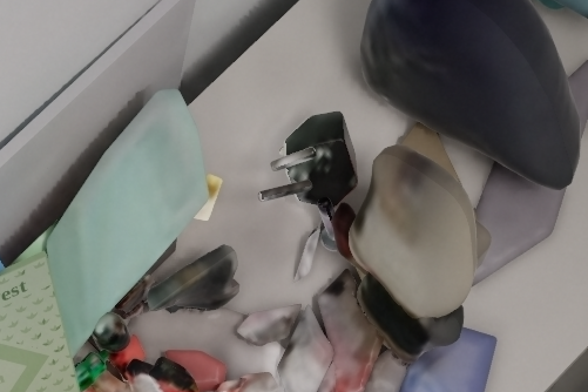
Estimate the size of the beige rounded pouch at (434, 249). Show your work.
Real span ≈ 18.0 cm
Opposite edges: (369, 184), (471, 286)
Span in pixels = √((471 − 369)² + (286 − 184)²) = 144 px
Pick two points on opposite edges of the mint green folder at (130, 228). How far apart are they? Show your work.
Real span ≈ 13.1 cm
Opposite edges: (82, 187), (161, 254)
Span in pixels = √((161 − 82)² + (254 − 187)²) = 104 px
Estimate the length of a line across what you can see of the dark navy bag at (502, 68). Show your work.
Real span ≈ 29.1 cm
Opposite edges: (372, 0), (577, 108)
Span in pixels = √((577 − 372)² + (108 − 0)²) = 232 px
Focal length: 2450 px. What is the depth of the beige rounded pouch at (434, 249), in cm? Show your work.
Depth = focal length × real span / span in pixels = 2450 × 18.0 / 144 = 306.2 cm
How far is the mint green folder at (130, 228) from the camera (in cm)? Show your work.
Depth = focal length × real span / span in pixels = 2450 × 13.1 / 104 = 308.6 cm
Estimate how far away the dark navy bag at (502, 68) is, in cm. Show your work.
Depth = focal length × real span / span in pixels = 2450 × 29.1 / 232 = 307.3 cm
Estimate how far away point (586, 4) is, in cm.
311.9
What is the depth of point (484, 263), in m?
3.140
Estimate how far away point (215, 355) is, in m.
3.094
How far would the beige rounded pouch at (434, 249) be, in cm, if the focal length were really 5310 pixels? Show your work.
Depth = focal length × real span / span in pixels = 5310 × 18.0 / 144 = 663.8 cm
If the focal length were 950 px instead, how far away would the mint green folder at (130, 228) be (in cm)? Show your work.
Depth = focal length × real span / span in pixels = 950 × 13.1 / 104 = 119.7 cm
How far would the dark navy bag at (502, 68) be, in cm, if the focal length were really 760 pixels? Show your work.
Depth = focal length × real span / span in pixels = 760 × 29.1 / 232 = 95.3 cm
